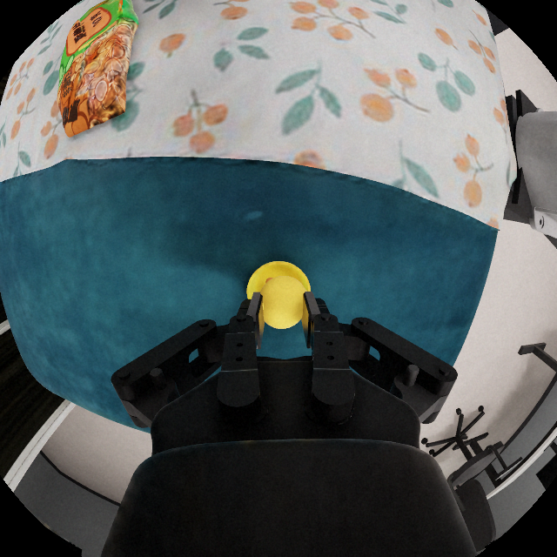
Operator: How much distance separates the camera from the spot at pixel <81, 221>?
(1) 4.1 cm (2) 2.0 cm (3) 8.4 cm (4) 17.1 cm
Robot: (4) 17.1 cm
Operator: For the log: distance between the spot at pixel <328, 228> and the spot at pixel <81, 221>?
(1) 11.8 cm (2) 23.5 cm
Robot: (2) 23.5 cm
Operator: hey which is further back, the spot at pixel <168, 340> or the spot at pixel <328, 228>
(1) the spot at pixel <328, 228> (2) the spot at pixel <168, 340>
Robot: (1) the spot at pixel <328, 228>
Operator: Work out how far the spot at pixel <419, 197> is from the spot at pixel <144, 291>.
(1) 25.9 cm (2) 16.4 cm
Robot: (1) 25.9 cm
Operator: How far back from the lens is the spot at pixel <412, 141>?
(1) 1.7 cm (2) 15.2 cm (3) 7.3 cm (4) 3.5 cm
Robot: (2) 15.2 cm
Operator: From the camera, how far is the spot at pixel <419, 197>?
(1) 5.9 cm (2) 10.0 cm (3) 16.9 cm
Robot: (3) 16.9 cm
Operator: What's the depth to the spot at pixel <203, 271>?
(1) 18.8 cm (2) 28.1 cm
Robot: (1) 18.8 cm
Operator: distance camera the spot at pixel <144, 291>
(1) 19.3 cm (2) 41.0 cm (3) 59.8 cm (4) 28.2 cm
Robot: (1) 19.3 cm
